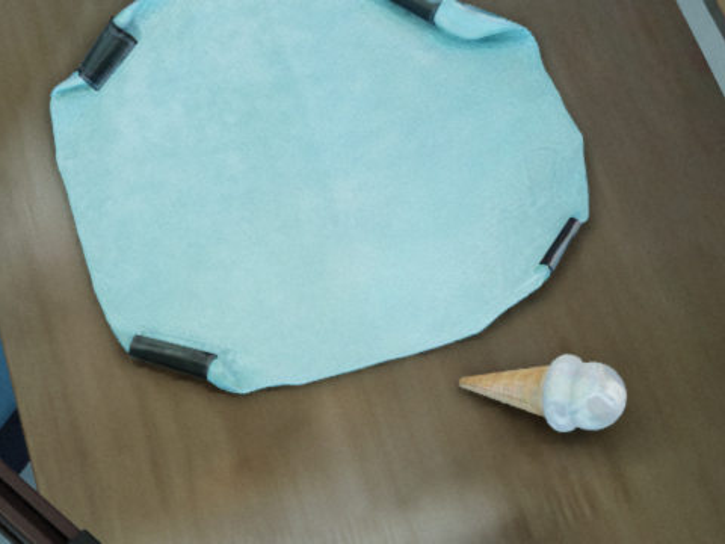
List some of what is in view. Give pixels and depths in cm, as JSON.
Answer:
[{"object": "turquoise cloth", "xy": [259, 126], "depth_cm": 148.0}]

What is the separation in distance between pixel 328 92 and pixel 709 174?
0.788 ft

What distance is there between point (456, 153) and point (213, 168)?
0.489 ft

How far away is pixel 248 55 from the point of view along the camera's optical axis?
1512mm

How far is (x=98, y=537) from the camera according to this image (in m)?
1.32

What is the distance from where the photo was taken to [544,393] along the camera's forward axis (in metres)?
1.33

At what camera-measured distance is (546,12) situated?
153.6 cm

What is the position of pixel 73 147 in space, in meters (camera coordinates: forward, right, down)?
(1.472, -0.178, -0.077)

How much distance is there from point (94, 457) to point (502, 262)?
26.8 cm

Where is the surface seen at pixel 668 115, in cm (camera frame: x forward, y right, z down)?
(148.6, 18.9, -9.7)

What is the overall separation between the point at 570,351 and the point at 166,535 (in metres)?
0.26

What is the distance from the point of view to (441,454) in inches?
53.06

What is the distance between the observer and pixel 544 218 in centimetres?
143.7

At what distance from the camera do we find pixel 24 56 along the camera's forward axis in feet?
4.99

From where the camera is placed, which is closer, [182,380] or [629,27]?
[182,380]

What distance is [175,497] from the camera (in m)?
1.33

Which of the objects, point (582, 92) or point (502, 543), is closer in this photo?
point (502, 543)

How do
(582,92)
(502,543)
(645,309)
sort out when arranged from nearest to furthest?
(502,543) < (645,309) < (582,92)
